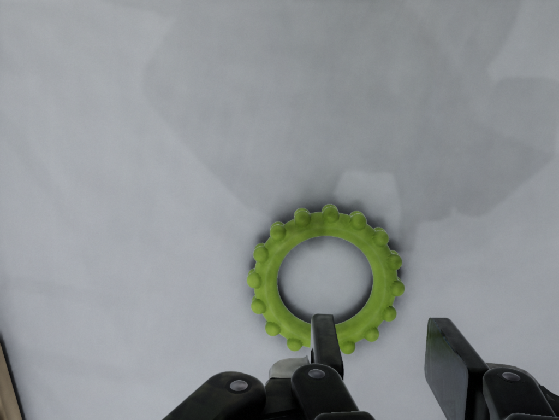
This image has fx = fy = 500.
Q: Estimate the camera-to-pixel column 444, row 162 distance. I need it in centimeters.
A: approx. 21.2 centimetres
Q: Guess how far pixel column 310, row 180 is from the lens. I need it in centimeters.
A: approx. 21.4 centimetres
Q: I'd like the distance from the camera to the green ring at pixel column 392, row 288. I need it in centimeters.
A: approx. 21.1 centimetres
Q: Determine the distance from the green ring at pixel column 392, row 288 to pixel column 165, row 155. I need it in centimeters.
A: approx. 11.3 centimetres
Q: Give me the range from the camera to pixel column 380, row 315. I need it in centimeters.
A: approx. 21.5 centimetres
